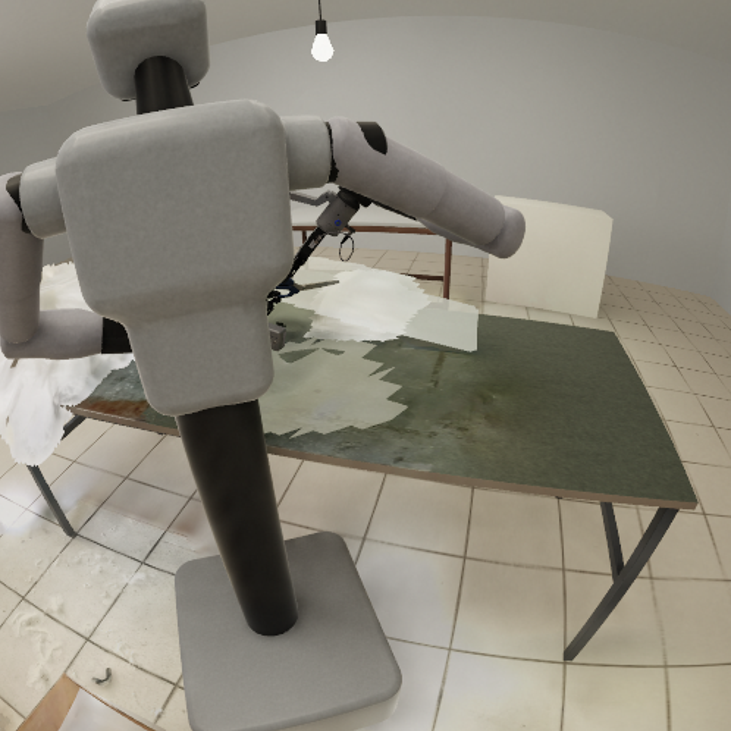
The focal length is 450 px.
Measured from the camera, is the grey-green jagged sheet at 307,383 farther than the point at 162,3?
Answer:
Yep.
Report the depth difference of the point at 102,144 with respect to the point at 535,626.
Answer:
-75.3cm.
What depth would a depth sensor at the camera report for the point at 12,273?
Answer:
45.7cm.
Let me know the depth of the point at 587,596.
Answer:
117.8cm.
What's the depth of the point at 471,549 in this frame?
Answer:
138.4cm.
